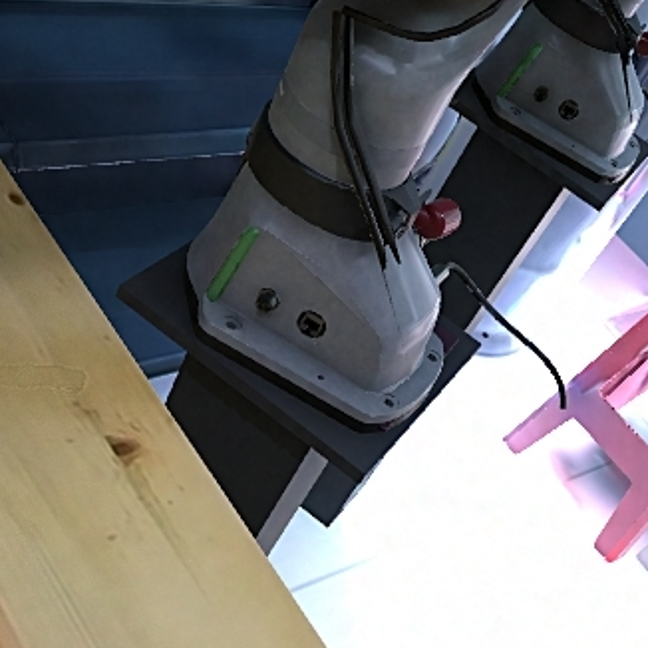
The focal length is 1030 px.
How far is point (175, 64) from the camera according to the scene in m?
1.492

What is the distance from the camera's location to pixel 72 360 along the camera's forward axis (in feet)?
2.348

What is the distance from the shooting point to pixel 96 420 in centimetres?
68.5

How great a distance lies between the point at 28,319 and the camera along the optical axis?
72.8cm

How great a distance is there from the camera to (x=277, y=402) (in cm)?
76.4

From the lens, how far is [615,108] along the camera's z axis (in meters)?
1.230

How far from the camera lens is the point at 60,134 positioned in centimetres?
126.7

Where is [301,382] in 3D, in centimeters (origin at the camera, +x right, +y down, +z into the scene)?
(-1.7, 4.5, 76.8)

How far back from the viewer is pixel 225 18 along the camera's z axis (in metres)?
1.649

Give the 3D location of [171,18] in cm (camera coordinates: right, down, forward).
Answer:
(-22.6, -44.4, 158.2)

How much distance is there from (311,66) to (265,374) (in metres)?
0.221

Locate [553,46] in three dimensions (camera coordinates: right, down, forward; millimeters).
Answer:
(256, -306, 1220)

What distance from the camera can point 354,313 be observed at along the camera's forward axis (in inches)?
29.51
